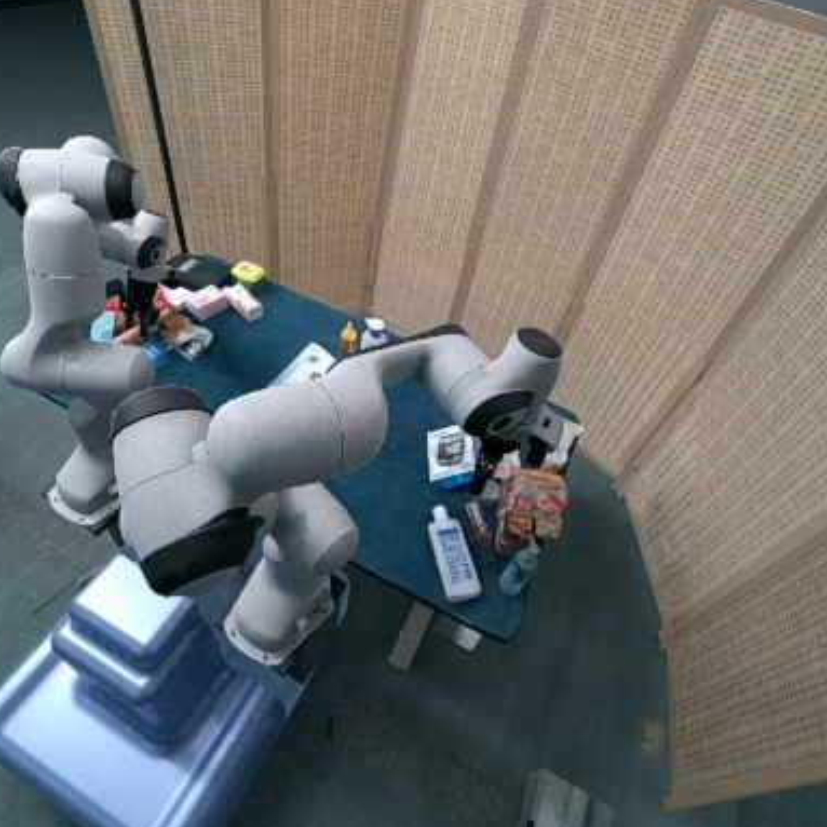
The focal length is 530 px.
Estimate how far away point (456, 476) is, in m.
1.288
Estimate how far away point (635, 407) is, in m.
2.072
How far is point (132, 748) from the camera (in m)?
1.164
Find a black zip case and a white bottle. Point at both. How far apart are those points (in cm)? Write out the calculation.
Black zip case: at (193, 270), depth: about 170.9 cm
White bottle: at (456, 571), depth: about 115.0 cm
Gap in the image plane: about 111.1 cm
Depth gap = 170.9 - 115.0 = 55.9 cm
Distance = sqrt(gap in the image plane^2 + depth gap^2) = sqrt(111.1^2 + 55.9^2) = 124.4 cm
